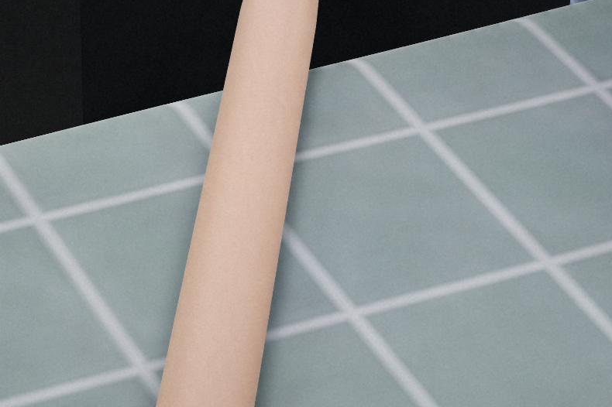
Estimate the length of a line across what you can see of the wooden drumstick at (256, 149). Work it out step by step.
Physical size ≈ 1.5 cm
Opposite edges: (212, 140), (294, 157)
Size in pixels = √((294 − 212)² + (157 − 140)²) = 84 px
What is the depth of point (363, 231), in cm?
48.3
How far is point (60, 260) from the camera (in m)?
0.471
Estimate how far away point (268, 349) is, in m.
0.452
